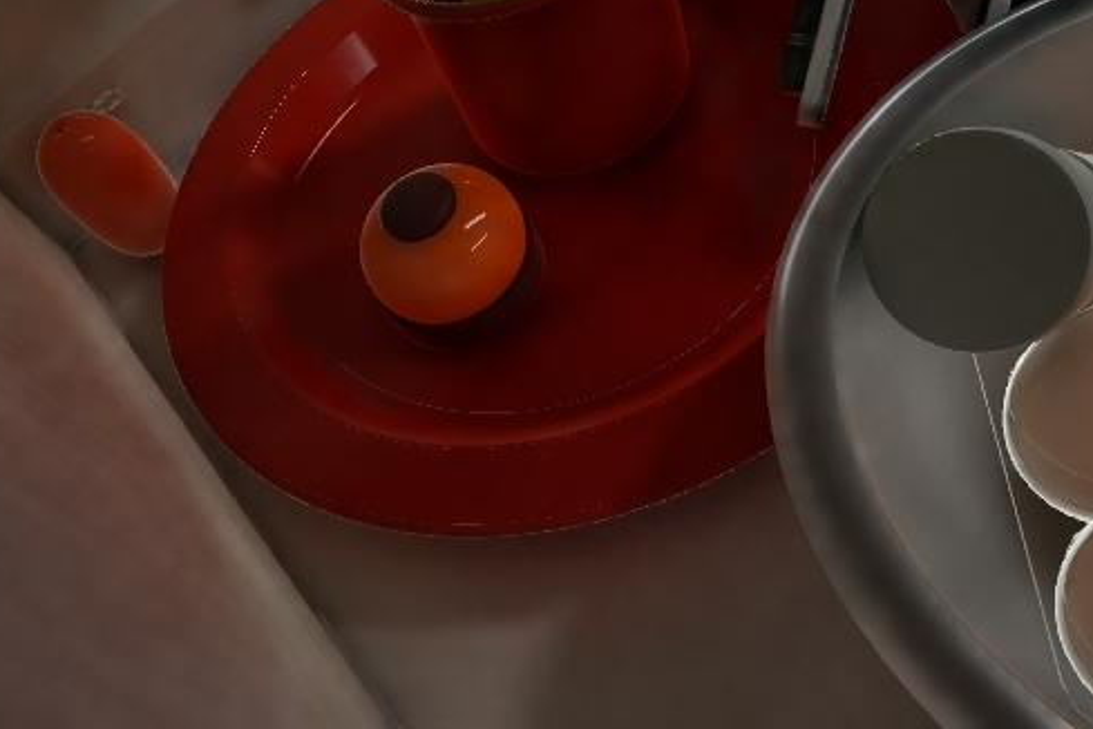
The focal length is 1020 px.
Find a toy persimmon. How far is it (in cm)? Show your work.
Position in the image: (441, 256)
Edges: (395, 183), (506, 330)
Size in pixels = √((506 - 395)² + (330 - 183)²) = 184 px
Real size ≈ 5.5 cm
Distance = focal length · real size / size in pixels = 1020 · 5.5 / 184 = 30.5 cm
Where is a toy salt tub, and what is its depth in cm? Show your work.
Position in the image: (1011, 220)
Edges: (1004, 129), (1004, 351)
Size in pixels = 351 - 129 = 222 px
Real size ≈ 4.0 cm
Distance = focal length · real size / size in pixels = 1020 · 4.0 / 222 = 18.4 cm
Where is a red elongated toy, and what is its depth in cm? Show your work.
Position in the image: (68, 155)
Edges: (74, 218), (147, 145)
Size in pixels = √((147 - 74)² + (218 - 145)²) = 103 px
Real size ≈ 3.7 cm
Distance = focal length · real size / size in pixels = 1020 · 3.7 / 103 = 36.6 cm
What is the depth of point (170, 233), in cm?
36.1
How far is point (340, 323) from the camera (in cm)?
33.7
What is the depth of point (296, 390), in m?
0.304
